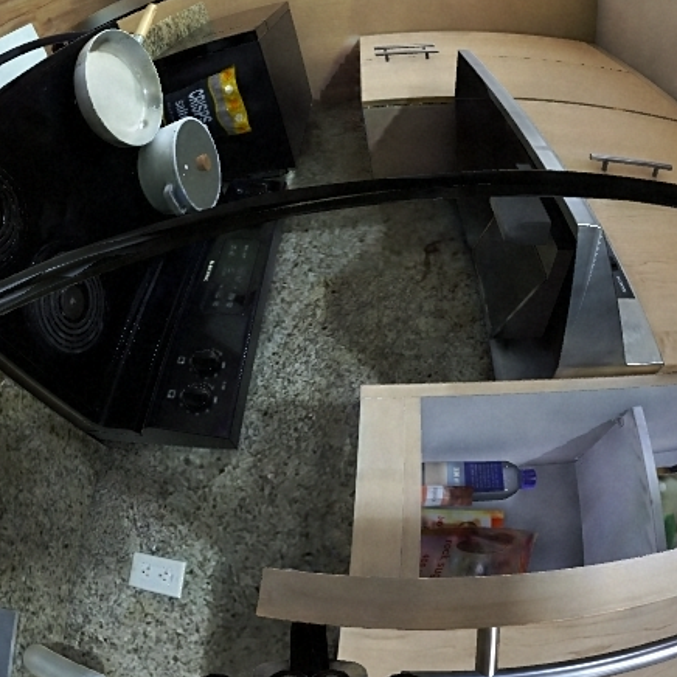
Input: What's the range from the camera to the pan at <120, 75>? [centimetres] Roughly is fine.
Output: Its depth is about 69 centimetres.
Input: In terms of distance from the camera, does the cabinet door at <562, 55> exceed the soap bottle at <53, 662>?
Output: Yes.
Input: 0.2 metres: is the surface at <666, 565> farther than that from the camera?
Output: No.
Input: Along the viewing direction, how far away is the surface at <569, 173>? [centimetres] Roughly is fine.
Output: It's roughly 9 centimetres from the lens.
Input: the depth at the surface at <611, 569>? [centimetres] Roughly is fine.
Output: About 10 centimetres from the camera.
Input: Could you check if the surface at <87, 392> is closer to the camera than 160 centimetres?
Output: Yes.
